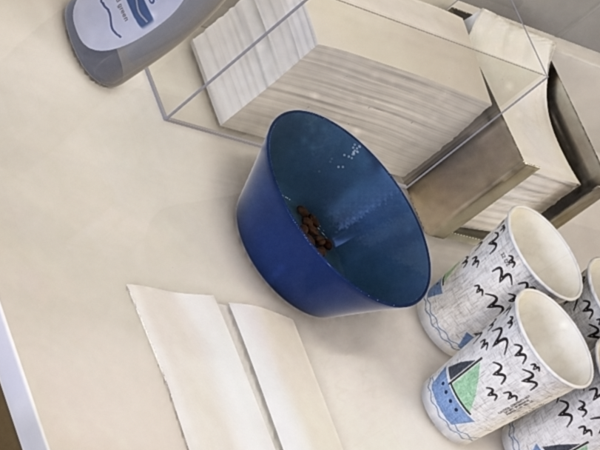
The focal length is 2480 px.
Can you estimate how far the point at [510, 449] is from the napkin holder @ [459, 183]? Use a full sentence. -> Going straight from the napkin holder @ [459, 183] to the point at [510, 449] covers 0.24 metres.
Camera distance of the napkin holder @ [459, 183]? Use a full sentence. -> The distance from the camera to the napkin holder @ [459, 183] is 2.07 metres.
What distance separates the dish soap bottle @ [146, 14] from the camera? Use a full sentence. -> The dish soap bottle @ [146, 14] sits 1.79 metres from the camera.
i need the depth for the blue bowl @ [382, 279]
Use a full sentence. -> The blue bowl @ [382, 279] sits 1.92 metres from the camera.
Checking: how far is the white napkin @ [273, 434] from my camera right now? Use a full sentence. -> Relative to the camera, the white napkin @ [273, 434] sits at a depth of 1.74 metres.
